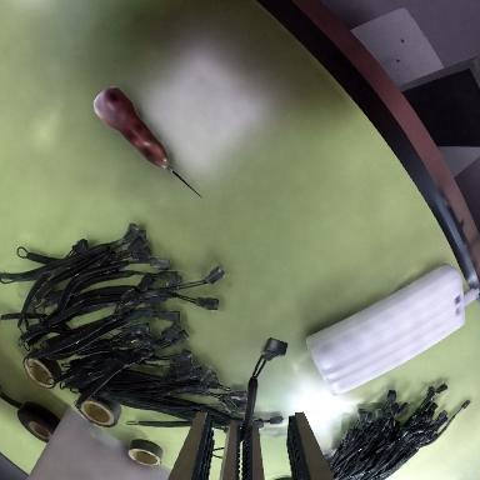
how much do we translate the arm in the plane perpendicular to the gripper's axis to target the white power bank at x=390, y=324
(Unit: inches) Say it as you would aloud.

right by five inches / up by one inch

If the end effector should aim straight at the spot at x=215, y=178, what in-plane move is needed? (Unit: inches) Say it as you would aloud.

left by one inch / up by five inches

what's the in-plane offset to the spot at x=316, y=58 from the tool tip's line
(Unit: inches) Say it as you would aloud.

right by two inches / up by nine inches

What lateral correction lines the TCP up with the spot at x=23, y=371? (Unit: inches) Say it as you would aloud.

left by twelve inches

